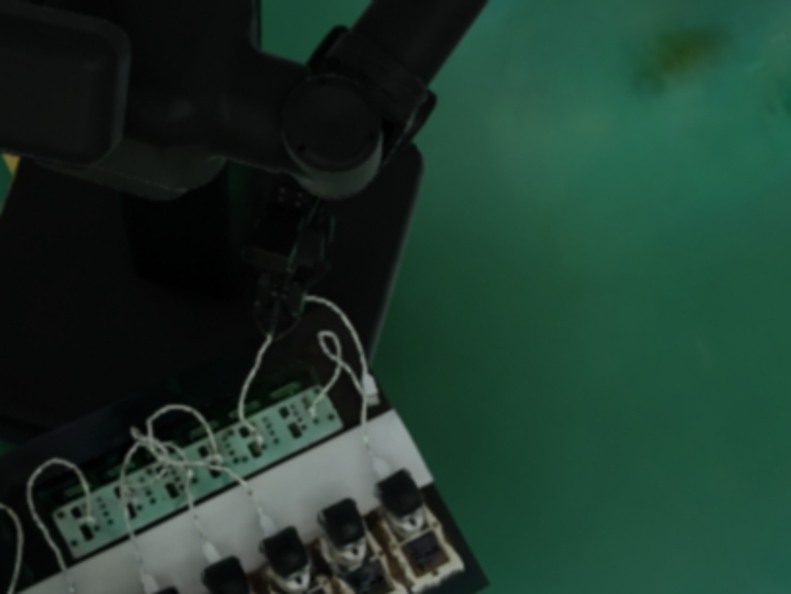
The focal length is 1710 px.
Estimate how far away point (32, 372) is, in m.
2.414
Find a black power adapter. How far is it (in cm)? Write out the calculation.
Pixel: (400, 501)
Opposite edges: (388, 475), (411, 521)
Size in pixels = sqrt((411 - 388)^2 + (521 - 475)^2) = 51 px
True size: about 5.9 cm
Depth = focal length * true size / size in pixels = 1710 * 5.9 / 51 = 197.8 cm
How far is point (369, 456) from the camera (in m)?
1.952
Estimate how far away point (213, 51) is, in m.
1.455
